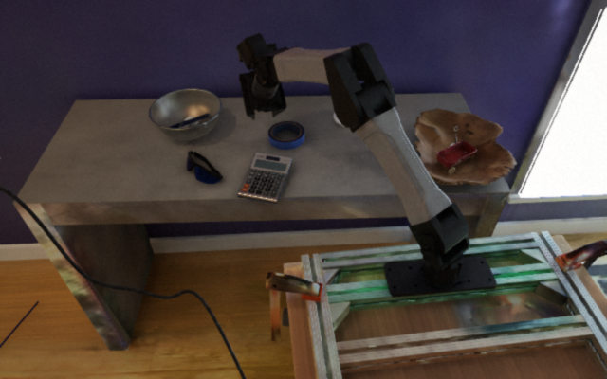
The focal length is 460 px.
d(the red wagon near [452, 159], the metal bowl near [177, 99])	77.7 centimeters
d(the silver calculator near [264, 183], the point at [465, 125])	57.2 centimeters
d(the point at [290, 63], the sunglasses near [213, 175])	37.4 centimeters
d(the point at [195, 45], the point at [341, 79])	71.5 centimeters
